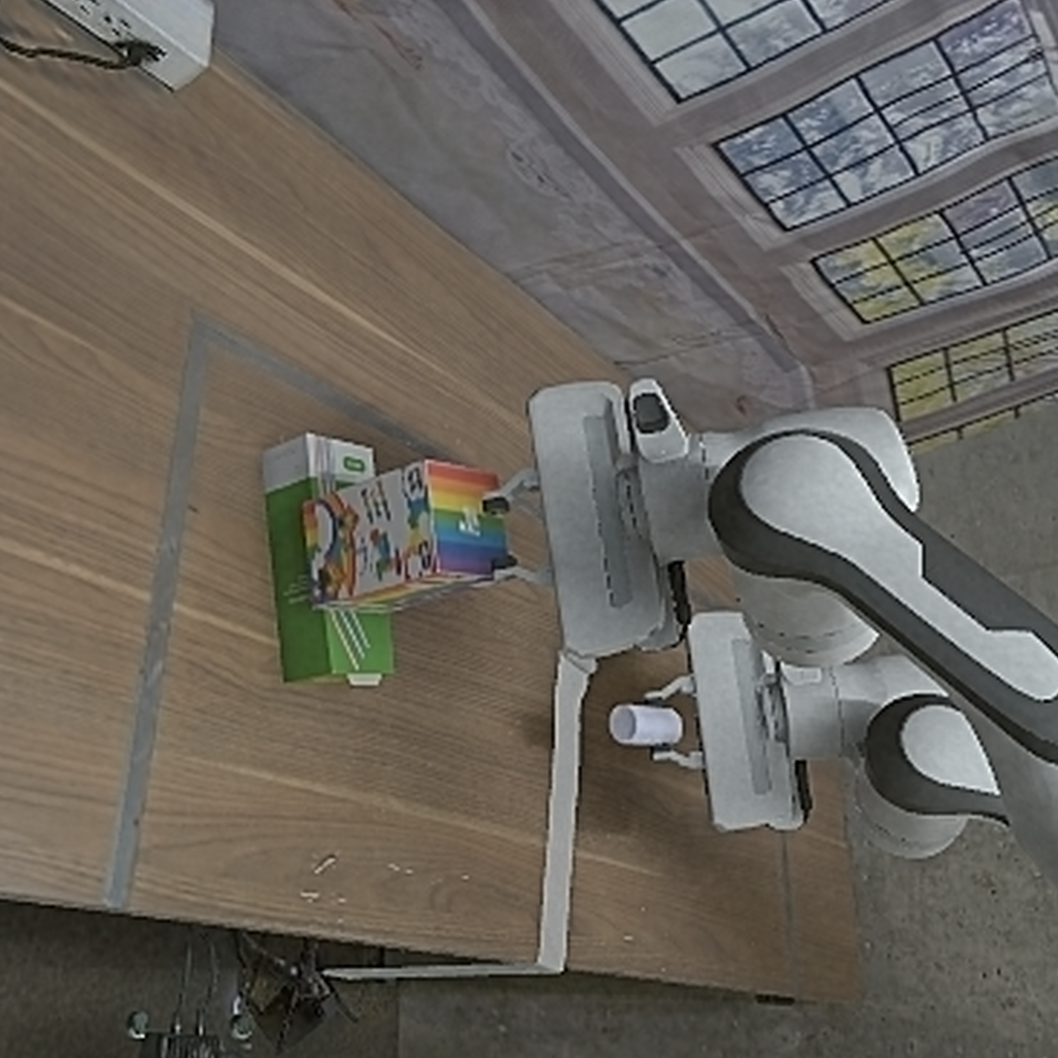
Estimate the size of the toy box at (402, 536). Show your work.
Real size ≈ 14.3 cm
Endpoints: (309, 561), (484, 515)
Size in the image = √((484 − 309)² + (561 − 515)²) = 181 px
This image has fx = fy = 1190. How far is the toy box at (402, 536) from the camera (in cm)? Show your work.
Distance from the camera = focal length × real size / size in the image = 1190 × 14.3 / 181 = 94.0 cm
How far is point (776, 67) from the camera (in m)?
1.035
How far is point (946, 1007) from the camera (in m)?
1.612
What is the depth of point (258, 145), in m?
1.088
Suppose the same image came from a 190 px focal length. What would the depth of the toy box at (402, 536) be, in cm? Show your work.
Distance from the camera = focal length × real size / size in the image = 190 × 14.3 / 181 = 15.0 cm
